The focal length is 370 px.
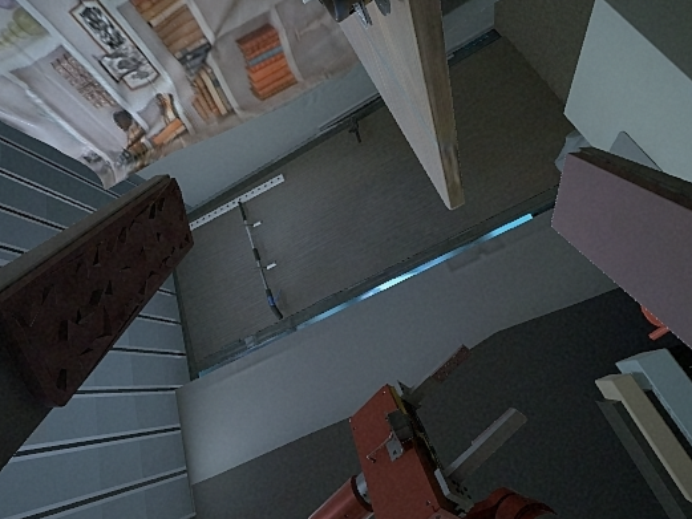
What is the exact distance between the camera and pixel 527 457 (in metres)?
1.366

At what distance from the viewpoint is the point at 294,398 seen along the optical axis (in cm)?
175.1

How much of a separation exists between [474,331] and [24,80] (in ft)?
5.414

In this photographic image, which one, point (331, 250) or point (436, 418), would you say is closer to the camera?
point (436, 418)

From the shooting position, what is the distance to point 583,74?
113.3 cm

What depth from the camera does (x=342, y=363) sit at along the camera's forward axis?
1.724 metres

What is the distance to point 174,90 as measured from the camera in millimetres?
1015

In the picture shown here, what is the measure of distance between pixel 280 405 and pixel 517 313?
1.122 m

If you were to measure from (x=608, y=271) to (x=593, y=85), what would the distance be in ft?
4.424

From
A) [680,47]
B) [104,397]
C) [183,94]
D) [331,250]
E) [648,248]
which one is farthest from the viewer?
[331,250]

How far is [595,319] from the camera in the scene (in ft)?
4.639

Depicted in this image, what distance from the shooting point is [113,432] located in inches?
61.78

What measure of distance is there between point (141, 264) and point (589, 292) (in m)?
1.715

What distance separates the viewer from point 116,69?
0.907 m

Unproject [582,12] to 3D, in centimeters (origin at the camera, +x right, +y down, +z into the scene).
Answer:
(89.2, -93.8, 141.6)

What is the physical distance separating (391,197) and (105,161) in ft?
4.349

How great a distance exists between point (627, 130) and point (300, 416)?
160.9 cm

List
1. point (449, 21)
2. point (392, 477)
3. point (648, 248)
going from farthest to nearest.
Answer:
point (449, 21), point (392, 477), point (648, 248)

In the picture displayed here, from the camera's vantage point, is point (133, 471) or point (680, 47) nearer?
point (680, 47)

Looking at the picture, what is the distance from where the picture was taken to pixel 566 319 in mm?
1444

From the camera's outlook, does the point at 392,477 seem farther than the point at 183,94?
No

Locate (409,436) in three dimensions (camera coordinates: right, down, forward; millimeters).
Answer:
(67, 188, 408)

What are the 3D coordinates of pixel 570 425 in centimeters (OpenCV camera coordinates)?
(77.6, 57.5, 134.7)
